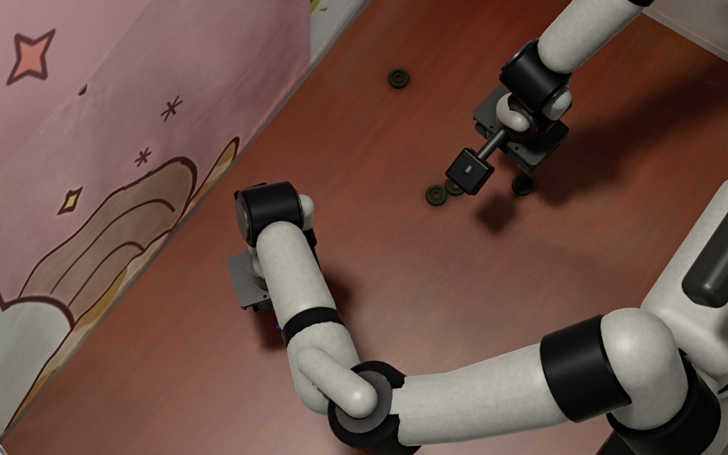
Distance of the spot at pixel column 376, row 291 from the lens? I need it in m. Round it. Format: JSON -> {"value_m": 2.2}
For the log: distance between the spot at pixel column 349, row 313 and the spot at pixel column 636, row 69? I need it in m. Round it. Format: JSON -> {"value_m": 0.5}
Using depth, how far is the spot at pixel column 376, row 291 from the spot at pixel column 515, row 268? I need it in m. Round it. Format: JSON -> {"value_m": 0.2}
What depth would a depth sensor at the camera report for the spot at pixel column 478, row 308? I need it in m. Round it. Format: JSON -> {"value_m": 2.2}
